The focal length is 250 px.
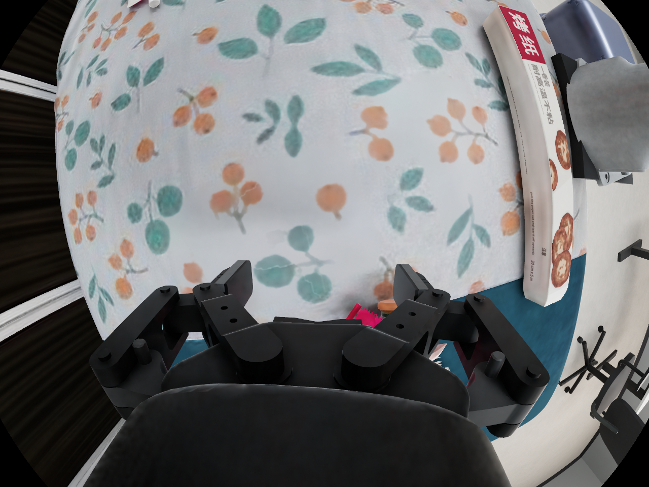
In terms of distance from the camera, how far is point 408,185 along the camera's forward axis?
21.2 centimetres

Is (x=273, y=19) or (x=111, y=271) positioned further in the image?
(x=111, y=271)

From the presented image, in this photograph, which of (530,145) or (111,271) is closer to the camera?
(530,145)

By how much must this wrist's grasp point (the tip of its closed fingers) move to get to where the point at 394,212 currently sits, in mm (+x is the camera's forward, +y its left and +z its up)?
(64, -63, 46)

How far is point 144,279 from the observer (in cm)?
22.8

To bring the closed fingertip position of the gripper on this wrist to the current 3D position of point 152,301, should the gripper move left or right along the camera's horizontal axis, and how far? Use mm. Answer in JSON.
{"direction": "left", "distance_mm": 70}

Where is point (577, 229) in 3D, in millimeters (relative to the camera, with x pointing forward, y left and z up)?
(219, -339, 19)

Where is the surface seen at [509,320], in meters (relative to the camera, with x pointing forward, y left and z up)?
(0.242, -0.224, -0.093)

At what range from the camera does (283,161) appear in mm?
208

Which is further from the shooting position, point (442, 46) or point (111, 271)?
point (111, 271)

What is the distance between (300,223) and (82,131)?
310 millimetres

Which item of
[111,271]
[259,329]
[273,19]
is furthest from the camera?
[111,271]

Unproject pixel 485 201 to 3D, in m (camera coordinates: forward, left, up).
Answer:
(0.214, -0.160, 0.042)

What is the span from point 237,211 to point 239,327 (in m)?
0.166

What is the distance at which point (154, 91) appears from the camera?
0.190 meters

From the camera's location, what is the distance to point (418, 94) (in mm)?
195

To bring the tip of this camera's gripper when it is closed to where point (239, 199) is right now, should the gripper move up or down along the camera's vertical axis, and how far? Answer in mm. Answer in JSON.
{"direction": "up", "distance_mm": 58}

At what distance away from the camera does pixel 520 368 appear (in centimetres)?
5.1

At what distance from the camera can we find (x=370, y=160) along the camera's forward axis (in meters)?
0.208

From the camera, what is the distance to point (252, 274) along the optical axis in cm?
22.6

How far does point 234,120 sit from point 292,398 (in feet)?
0.757

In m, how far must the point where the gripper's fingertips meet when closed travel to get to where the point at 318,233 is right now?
0.073

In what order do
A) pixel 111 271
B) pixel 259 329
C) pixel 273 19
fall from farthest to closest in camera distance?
pixel 111 271, pixel 273 19, pixel 259 329

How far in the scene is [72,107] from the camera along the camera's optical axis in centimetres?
18.4

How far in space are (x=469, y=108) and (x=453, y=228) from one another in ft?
0.400

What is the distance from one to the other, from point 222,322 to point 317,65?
222 mm

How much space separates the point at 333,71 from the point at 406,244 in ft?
0.562
